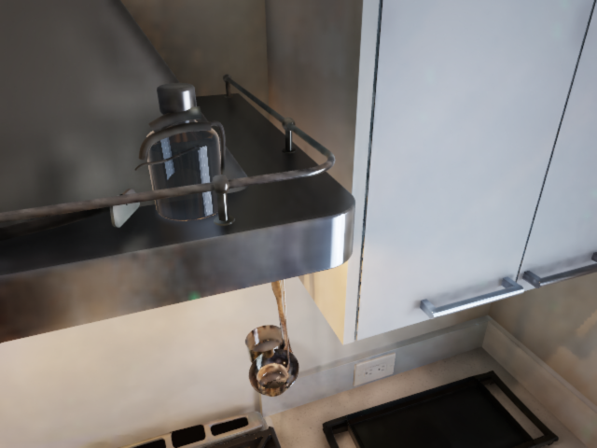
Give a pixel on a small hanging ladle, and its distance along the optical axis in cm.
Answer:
(270,382), 69.5 cm

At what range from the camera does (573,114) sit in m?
0.597

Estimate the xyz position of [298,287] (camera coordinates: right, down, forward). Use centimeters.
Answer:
(-0.1, 14.5, 98.5)

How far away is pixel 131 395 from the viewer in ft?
3.112

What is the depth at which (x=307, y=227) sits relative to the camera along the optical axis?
32.5cm

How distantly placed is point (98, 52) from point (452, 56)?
368mm

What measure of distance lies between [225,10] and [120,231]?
0.506 meters

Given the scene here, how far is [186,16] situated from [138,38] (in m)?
0.352

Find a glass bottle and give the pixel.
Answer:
(177,147)

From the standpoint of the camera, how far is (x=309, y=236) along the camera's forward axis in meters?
0.330

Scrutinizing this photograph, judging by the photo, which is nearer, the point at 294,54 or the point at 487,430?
the point at 294,54

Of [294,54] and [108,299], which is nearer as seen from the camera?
[108,299]

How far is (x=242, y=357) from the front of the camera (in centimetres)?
101.8

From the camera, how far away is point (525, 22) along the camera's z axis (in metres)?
0.502

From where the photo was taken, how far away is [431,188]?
56.0 centimetres

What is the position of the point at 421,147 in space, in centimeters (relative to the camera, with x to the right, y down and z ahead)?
(15.0, -9.3, 52.6)

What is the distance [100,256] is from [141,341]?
685mm

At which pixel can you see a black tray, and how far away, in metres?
[452,407], 1.107 metres

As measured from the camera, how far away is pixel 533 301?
113.1cm

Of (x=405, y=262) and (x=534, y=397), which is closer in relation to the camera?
(x=405, y=262)
